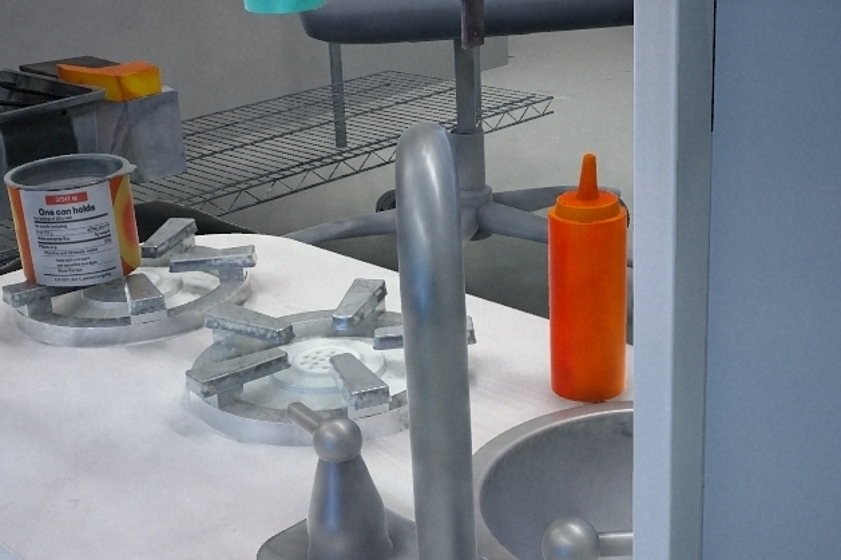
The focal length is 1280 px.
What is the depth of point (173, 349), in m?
0.661
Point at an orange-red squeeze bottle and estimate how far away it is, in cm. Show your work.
Pixel: (590, 314)
Edges: (587, 200), (587, 402)
Span in pixels = 402 - 200 = 202 px
Physical span ≈ 9.4 cm
Depth = focal length · physical span / span in pixels = 1280 · 9.4 / 202 = 59.6 cm
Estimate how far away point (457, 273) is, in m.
0.372
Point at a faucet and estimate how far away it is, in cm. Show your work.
Pixel: (428, 171)
Edges: (404, 352), (467, 348)
Span in pixels = √((467 - 404)² + (352 - 348)²) = 63 px
Physical span ≈ 1.9 cm
Depth = focal length · physical span / span in pixels = 1280 · 1.9 / 63 = 38.6 cm
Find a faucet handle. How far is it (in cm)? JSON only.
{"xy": [350, 545], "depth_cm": 43.2}
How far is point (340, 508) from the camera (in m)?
0.429
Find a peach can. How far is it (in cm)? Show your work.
Pixel: (56, 239)
Edges: (17, 239), (136, 222)
Span in pixels = √((136 - 17)² + (239 - 222)²) = 120 px
Physical span ≈ 6.2 cm
Depth = focal length · physical span / span in pixels = 1280 · 6.2 / 120 = 66.1 cm
